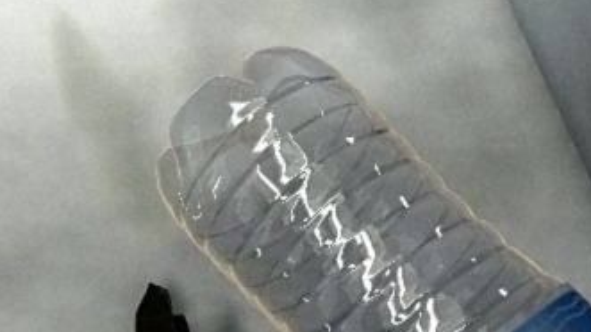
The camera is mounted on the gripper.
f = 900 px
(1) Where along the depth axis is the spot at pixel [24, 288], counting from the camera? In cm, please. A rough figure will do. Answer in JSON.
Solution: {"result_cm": 26}
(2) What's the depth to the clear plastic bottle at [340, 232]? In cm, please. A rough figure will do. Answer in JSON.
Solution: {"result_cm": 22}
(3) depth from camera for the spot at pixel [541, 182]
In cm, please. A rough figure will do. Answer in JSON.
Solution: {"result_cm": 31}
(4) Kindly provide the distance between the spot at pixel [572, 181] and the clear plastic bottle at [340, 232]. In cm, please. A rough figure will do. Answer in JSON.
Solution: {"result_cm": 12}
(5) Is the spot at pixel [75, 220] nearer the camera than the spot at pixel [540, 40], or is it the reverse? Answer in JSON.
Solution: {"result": "spot at pixel [75, 220]"}
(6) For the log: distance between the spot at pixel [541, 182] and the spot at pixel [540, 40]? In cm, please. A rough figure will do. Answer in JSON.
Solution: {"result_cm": 5}
